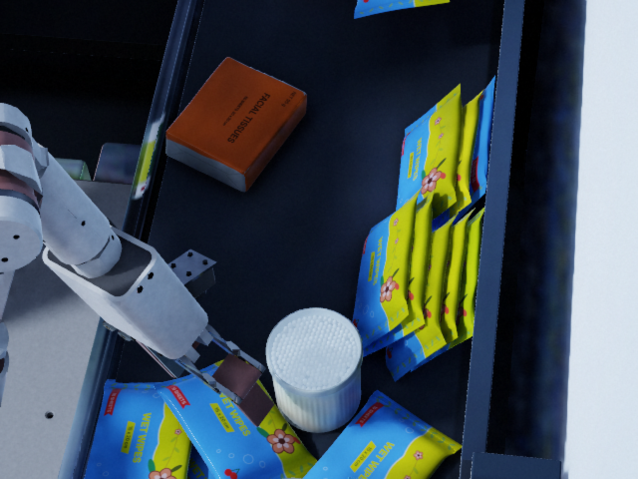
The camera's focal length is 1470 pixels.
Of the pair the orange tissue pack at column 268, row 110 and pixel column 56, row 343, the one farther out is pixel column 56, row 343.
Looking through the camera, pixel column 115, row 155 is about 224 centimeters away.
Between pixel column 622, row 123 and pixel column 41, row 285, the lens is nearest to pixel column 622, row 123.
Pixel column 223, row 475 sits 117 centimeters from the camera.
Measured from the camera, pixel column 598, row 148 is 82 centimeters away.
